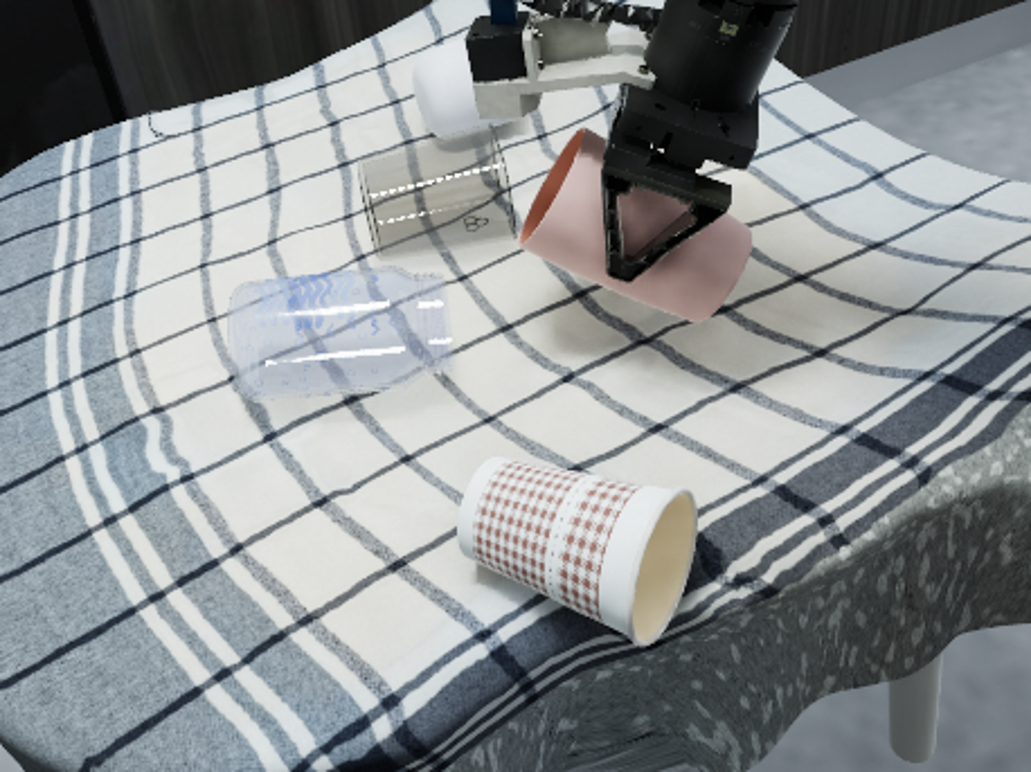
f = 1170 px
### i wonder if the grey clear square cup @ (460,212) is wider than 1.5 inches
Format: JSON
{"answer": true}

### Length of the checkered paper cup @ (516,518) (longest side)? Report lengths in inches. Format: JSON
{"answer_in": 4.3}

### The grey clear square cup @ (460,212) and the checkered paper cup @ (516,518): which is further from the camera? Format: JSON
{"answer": "grey clear square cup"}

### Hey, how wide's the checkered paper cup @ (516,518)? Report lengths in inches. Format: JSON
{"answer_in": 2.4}

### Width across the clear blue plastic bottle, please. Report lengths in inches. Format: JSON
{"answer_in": 2.7}

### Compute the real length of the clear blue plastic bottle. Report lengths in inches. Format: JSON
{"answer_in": 4.8}

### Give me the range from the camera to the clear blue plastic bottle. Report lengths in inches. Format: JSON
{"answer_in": 25.1}

